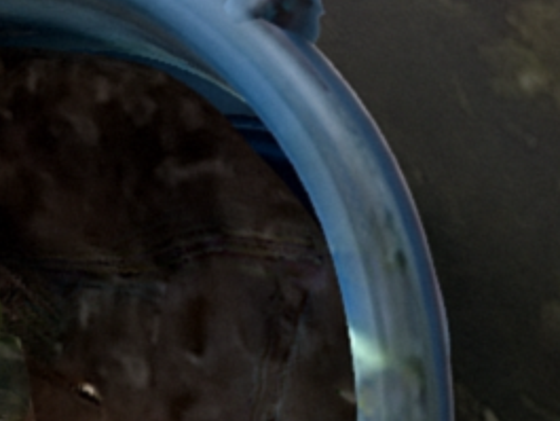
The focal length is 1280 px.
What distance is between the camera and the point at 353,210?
0.139 meters

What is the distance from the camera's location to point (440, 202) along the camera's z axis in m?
0.265

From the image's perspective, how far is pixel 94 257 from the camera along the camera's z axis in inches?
7.49

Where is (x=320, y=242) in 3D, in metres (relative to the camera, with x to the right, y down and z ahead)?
(0.006, 0.004, 0.177)

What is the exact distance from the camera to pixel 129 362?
0.623ft

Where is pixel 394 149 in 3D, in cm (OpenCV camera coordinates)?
(2.4, -1.3, 26.8)

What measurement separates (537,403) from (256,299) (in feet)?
0.325

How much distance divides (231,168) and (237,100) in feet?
0.244

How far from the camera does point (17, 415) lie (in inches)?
6.92

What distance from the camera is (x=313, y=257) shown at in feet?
0.580

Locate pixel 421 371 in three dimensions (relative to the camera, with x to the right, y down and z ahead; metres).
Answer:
(0.015, 0.017, 0.138)

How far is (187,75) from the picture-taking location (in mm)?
236

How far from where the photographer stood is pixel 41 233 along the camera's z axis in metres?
0.193

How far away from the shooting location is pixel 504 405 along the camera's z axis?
260 mm
